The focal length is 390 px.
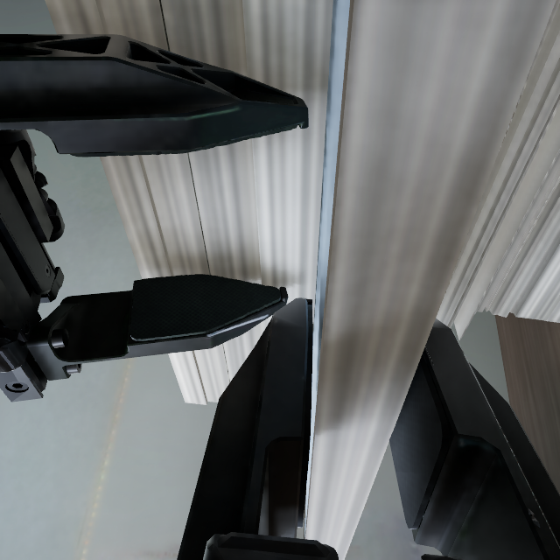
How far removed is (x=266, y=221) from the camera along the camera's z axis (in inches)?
4.92

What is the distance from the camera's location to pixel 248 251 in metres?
0.139

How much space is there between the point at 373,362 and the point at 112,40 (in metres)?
0.080

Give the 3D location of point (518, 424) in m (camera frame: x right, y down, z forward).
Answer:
(0.039, 0.024, 0.064)

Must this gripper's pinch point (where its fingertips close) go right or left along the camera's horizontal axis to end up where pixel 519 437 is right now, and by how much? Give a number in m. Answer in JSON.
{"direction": "right", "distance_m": 0.019}

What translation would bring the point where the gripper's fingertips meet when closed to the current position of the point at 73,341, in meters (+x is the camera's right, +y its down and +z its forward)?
(-0.084, 0.012, 0.016)

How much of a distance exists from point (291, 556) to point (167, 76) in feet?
0.258

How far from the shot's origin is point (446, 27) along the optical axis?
0.034m

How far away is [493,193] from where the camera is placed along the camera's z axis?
0.173 metres

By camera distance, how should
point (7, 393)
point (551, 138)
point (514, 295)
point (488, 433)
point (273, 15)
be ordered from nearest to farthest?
point (488, 433) → point (273, 15) → point (7, 393) → point (551, 138) → point (514, 295)

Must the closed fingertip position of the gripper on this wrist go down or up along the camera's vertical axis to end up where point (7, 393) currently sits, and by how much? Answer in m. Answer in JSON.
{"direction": "down", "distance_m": 0.026}

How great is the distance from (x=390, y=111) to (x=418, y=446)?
54 millimetres

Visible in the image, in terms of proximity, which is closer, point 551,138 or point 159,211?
point 159,211

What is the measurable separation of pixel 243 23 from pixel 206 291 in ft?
0.261

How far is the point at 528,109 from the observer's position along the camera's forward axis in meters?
0.146

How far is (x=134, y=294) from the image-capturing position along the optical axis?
13.2cm

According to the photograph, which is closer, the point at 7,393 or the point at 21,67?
the point at 21,67

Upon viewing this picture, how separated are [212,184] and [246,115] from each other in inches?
1.70

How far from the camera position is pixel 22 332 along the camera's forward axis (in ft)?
0.351

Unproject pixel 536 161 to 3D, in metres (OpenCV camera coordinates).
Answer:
(0.114, -0.053, 0.173)

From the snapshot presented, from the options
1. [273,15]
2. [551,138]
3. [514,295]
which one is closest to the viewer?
[273,15]

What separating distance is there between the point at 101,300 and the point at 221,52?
0.090 m

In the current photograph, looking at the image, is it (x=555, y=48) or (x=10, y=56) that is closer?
(x=10, y=56)

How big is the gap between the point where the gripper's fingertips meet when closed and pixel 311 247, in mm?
31

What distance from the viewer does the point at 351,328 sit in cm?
6.1

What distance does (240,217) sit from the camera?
130 millimetres

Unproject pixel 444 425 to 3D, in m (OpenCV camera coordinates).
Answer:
(0.024, 0.021, 0.056)
